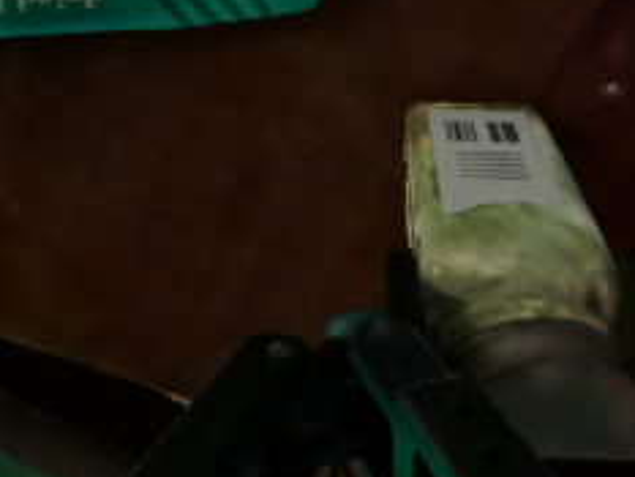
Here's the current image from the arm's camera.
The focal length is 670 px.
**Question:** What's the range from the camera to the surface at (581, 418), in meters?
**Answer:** approximately 0.131 m

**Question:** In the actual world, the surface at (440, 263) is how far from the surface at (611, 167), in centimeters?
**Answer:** approximately 10.9 cm

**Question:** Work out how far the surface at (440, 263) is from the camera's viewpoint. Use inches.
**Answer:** approximately 5.8 in

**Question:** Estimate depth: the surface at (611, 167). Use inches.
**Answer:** approximately 8.7 in

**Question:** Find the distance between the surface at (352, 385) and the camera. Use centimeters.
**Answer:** approximately 11.9 cm

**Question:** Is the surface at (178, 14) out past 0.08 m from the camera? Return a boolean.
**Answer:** true

